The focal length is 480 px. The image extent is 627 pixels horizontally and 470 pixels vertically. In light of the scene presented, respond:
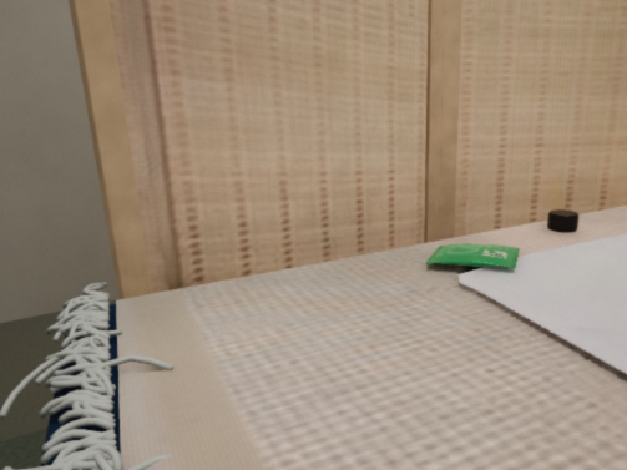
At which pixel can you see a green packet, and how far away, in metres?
(506, 252), 0.516 metres

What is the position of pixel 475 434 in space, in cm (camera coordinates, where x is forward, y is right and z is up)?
(27.0, 9.1, -11.2)

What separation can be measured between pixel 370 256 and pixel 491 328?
203 mm

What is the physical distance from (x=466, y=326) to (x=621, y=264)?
216 millimetres

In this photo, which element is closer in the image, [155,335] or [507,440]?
[507,440]

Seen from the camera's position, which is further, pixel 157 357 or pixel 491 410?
pixel 157 357

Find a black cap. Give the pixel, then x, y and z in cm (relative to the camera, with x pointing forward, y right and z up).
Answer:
(567,225), at (60.9, 32.5, 1.3)

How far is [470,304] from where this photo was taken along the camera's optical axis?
0.429 meters

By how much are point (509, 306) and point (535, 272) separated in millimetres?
89

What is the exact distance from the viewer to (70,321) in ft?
1.347

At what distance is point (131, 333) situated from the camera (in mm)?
406

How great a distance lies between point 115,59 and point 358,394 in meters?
0.367

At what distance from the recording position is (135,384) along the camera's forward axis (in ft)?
1.098

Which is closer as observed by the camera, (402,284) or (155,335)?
(155,335)

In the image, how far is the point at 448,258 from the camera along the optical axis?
0.511 meters

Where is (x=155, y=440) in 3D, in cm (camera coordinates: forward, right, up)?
(27.7, -9.1, -11.8)

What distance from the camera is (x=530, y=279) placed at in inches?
18.05

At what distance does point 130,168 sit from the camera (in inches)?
18.65

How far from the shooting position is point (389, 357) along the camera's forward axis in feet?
1.153
